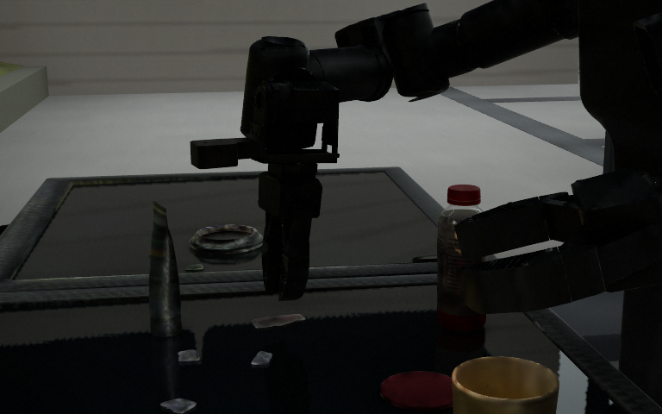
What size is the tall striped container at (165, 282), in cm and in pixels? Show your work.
Real size ≈ 16.0 cm
Opposite edges: (161, 205), (166, 337)
Apparent size = √((166 - 161)² + (337 - 205)²) = 132 px
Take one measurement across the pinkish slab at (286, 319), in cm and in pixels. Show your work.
Real size ≈ 6.7 cm
Opposite edges: (252, 323), (305, 318)
Apparent size = √((305 - 252)² + (323 - 318)²) = 53 px
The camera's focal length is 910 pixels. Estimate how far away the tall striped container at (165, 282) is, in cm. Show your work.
Depth = focal length · real size / apparent size = 910 · 16.0 / 132 = 110.3 cm
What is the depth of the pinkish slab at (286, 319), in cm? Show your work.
Depth = focal length · real size / apparent size = 910 · 6.7 / 53 = 115.0 cm
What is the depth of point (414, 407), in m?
0.904
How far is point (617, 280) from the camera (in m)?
0.546
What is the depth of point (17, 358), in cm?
104.2
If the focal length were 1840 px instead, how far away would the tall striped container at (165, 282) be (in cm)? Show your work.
Depth = focal length · real size / apparent size = 1840 · 16.0 / 132 = 223.0 cm
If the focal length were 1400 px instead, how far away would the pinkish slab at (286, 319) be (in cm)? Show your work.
Depth = focal length · real size / apparent size = 1400 · 6.7 / 53 = 177.0 cm
